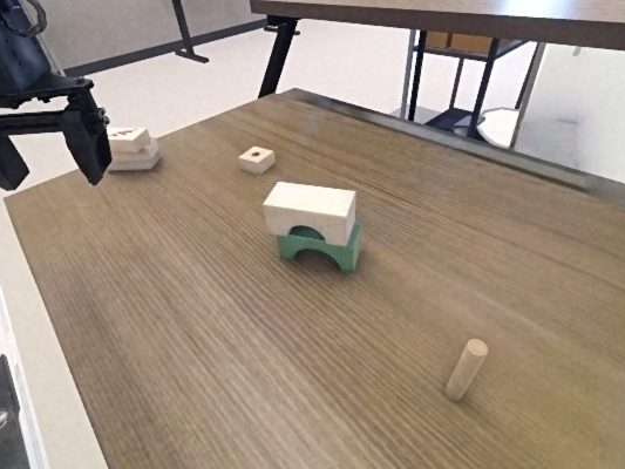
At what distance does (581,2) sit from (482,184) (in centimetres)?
16.3

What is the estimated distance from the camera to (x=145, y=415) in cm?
18.8

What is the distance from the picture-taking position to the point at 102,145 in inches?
9.25

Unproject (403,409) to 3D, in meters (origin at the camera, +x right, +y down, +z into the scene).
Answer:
(0.050, 0.096, 0.185)

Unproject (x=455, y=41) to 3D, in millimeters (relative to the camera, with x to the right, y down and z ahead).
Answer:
(619, -839, 1479)

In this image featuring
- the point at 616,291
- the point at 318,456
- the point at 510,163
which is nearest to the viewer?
the point at 318,456

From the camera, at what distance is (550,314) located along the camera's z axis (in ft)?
0.737

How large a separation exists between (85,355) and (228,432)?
0.116 meters

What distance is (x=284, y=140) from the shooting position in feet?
1.427

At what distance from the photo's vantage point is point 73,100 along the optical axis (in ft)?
0.656

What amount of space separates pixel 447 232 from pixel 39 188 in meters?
0.452

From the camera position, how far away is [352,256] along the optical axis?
0.806ft

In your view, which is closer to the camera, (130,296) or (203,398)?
(203,398)

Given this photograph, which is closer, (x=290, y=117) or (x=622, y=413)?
(x=622, y=413)

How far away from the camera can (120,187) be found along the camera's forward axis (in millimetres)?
374

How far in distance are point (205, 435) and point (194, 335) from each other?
2.57 inches

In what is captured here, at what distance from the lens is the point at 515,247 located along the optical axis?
10.65 inches
